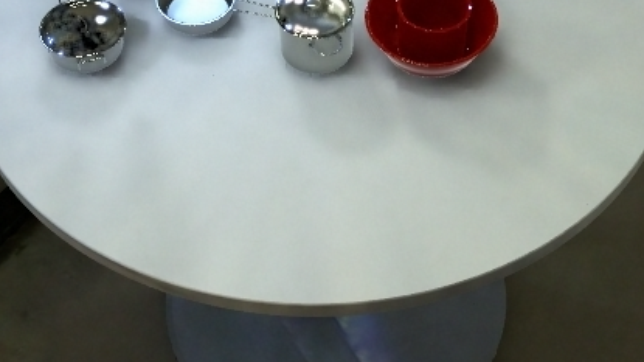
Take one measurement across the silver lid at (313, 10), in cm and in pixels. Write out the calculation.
Actual span ≈ 9.4 cm
Endpoints: (275, 10), (353, 10)
Span in the image = 353 − 275 = 78 px
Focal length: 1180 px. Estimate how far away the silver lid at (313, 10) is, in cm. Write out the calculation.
Depth = focal length × actual span / span in the image = 1180 × 9.4 / 78 = 142.2 cm
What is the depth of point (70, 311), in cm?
206.7
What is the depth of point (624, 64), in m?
1.48
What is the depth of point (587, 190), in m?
1.36
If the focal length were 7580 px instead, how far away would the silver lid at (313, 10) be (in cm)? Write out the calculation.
Depth = focal length × actual span / span in the image = 7580 × 9.4 / 78 = 913.5 cm
